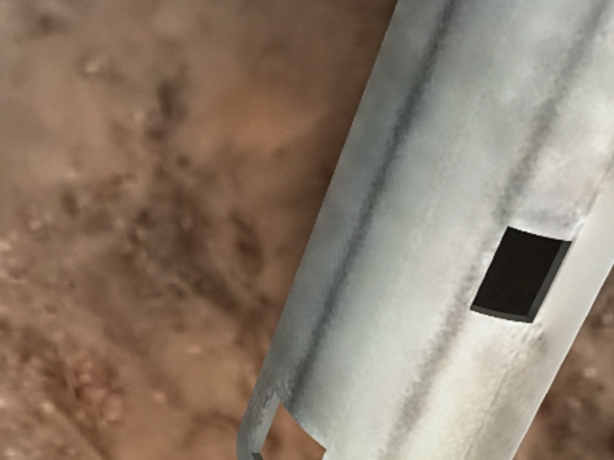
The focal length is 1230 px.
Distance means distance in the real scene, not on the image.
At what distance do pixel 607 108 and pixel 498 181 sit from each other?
2.3 centimetres

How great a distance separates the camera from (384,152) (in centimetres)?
23.3

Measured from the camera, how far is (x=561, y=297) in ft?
0.775

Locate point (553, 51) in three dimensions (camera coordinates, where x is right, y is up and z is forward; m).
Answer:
(0.042, 0.030, 0.208)

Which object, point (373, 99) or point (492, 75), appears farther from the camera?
point (373, 99)

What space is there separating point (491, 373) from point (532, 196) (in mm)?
40

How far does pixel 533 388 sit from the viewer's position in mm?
252

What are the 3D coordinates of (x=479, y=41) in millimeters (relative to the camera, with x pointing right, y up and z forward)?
(30, 33, 213)

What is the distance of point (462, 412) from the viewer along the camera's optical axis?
9.70 inches

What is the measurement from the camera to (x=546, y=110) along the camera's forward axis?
0.698 feet

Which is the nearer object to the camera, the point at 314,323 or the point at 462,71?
the point at 462,71

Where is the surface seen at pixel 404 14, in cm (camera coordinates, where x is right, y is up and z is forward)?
(1.8, 4.1, 23.0)

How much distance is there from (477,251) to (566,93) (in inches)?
1.37

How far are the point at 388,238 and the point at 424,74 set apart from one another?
3.3 cm

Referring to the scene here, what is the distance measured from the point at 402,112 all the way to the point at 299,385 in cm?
6.6

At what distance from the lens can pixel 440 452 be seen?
0.252 m

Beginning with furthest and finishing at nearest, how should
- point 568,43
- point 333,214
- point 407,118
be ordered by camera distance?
point 333,214, point 407,118, point 568,43

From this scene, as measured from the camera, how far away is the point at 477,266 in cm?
22.9

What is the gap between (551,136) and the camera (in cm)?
21.5

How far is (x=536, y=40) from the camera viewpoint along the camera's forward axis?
208mm

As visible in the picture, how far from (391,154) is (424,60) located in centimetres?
1.9

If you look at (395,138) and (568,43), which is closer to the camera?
(568,43)

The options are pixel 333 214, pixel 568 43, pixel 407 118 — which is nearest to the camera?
pixel 568 43
